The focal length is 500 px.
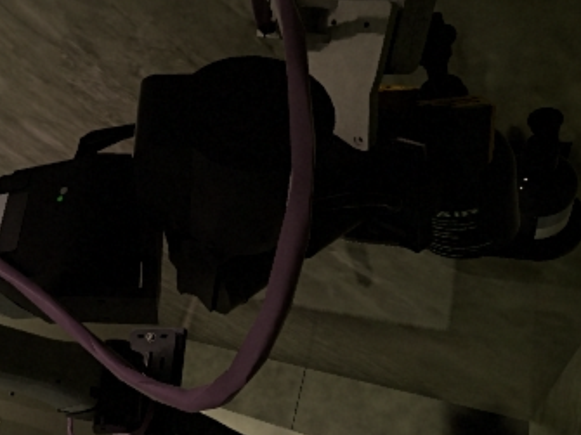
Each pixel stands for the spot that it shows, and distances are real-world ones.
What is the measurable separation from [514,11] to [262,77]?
339 millimetres

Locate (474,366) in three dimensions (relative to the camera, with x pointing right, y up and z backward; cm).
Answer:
(39.8, -35.3, -132.2)

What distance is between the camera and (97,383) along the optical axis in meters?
0.456

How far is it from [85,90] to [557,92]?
52.9cm

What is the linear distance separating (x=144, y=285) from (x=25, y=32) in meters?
0.503

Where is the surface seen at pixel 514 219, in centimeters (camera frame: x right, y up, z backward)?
(13.9, -0.2, -38.5)

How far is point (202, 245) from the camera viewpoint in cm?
21.3

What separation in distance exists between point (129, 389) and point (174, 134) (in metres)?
0.396

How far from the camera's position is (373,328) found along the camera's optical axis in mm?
1257

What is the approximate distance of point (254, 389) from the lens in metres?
1.846

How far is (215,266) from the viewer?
0.214 metres

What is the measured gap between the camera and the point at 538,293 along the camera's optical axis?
899 mm

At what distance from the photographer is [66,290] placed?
210 mm

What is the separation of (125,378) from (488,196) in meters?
0.265

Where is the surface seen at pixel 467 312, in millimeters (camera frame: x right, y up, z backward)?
(300, -178, -1036)

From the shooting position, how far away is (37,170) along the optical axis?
0.237 m

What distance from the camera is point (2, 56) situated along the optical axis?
1.993ft

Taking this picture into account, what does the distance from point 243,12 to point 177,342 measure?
0.402 metres
